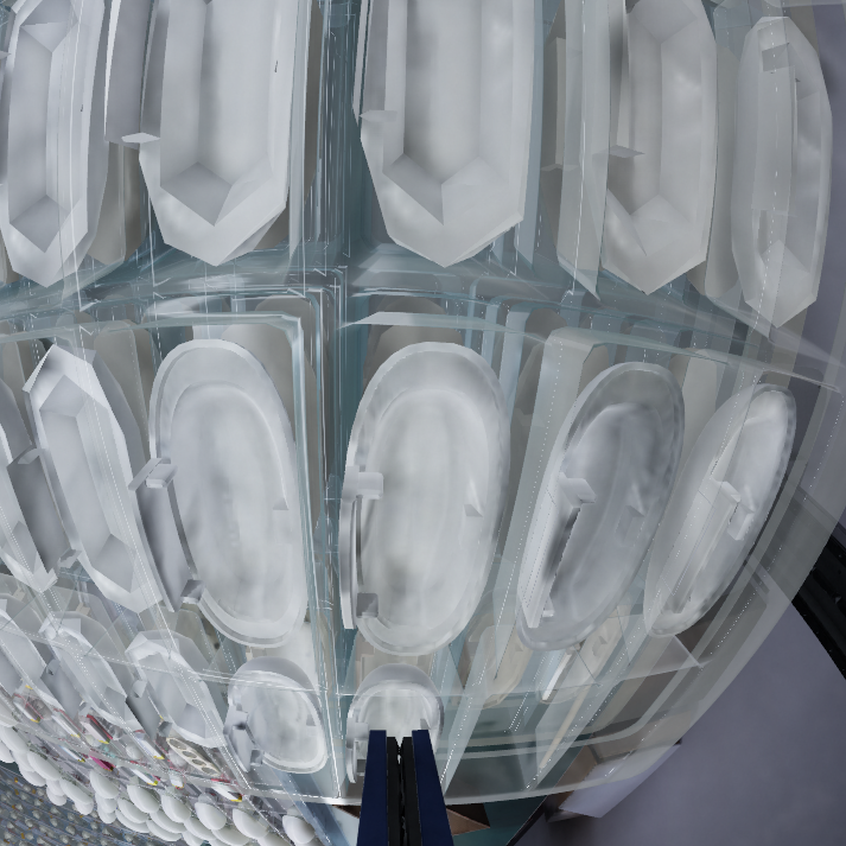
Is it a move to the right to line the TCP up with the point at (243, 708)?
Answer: no
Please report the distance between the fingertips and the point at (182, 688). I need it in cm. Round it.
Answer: Close to 7 cm.
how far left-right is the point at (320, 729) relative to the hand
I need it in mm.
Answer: I'd say 20 mm to the left.
